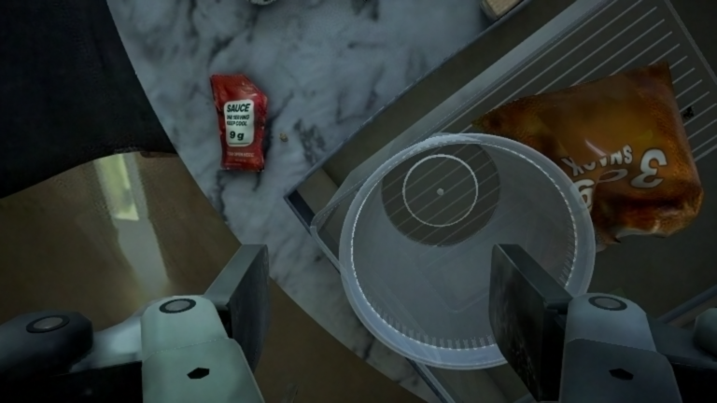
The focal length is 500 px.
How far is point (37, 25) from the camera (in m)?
0.60
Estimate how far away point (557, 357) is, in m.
0.09
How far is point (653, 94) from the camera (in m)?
0.30
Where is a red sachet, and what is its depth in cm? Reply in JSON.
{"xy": [250, 106], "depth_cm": 35.8}
